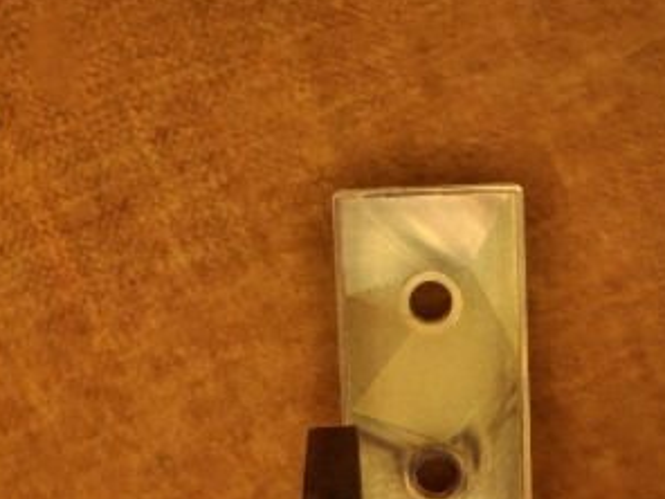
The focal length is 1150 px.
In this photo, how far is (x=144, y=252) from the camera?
9.93 inches

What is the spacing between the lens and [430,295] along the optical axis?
249mm

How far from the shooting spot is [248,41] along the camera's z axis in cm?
24.6

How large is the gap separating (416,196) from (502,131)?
0.02 m

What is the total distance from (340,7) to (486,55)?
0.107 feet

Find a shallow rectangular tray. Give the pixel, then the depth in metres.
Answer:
[461,394], 0.249 metres

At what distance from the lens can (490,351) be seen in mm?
247

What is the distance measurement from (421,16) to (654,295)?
3.10 inches

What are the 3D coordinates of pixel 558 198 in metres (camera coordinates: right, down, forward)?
(0.049, -0.011, 0.246)

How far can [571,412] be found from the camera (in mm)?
250

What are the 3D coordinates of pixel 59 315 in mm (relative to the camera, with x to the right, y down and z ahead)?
(-59, 15, 255)

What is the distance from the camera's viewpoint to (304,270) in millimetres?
251

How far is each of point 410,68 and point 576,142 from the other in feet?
0.13

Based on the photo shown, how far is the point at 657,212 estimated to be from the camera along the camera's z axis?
0.24m

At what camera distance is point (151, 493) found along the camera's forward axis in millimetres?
258
